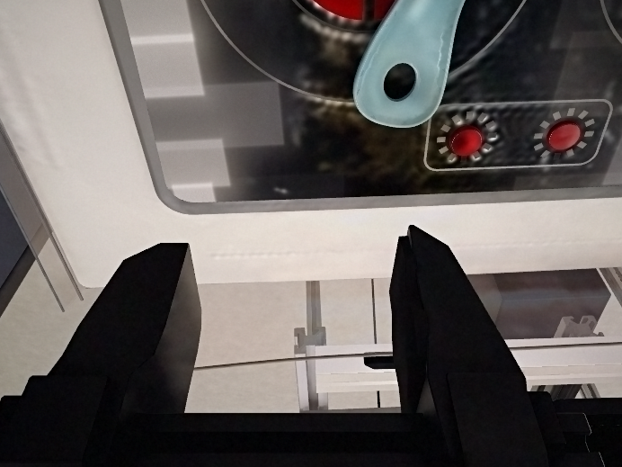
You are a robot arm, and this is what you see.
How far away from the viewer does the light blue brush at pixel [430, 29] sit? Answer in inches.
6.6 inches
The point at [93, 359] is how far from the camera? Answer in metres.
0.087 metres
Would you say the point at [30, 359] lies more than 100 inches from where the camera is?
no
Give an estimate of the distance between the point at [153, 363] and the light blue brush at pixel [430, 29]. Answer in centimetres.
13.3 centimetres
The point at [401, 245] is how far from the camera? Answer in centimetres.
10.9 centimetres
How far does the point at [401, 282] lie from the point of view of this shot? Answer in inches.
4.2 inches
